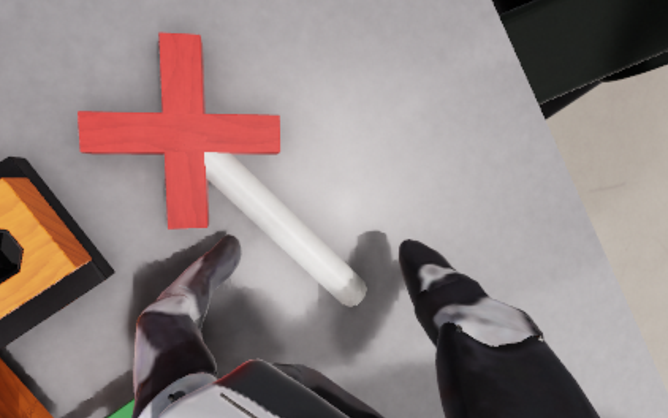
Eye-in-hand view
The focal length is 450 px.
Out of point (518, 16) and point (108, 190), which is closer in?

Point (108, 190)

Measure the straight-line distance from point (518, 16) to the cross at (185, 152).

35.4 centimeters

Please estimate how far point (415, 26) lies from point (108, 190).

13.0 centimeters

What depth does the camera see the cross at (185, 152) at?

15.0 centimeters

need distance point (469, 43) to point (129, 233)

15.0 centimeters

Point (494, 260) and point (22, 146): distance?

18.3 centimeters

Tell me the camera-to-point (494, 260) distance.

19.1 centimeters

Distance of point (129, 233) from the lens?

15.9 centimeters

